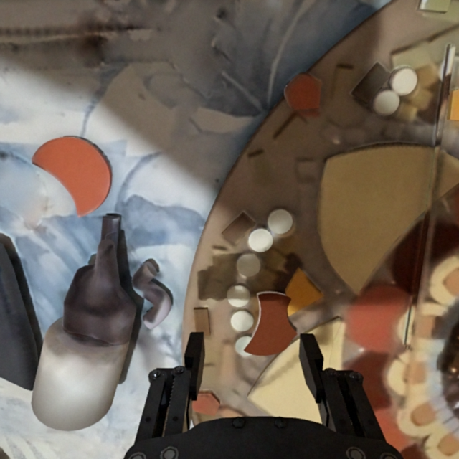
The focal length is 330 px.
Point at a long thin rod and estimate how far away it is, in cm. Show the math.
Pixel: (442, 115)
Edges: (406, 351), (453, 44)
Size in the image = sqrt((453 - 406)^2 + (351 - 44)^2) = 311 px
Physical size: about 18.8 cm
Depth = focal length * physical size / size in the image = 330 * 18.8 / 311 = 19.9 cm
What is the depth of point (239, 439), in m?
0.112
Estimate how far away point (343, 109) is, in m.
0.192
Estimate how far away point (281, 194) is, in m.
0.205
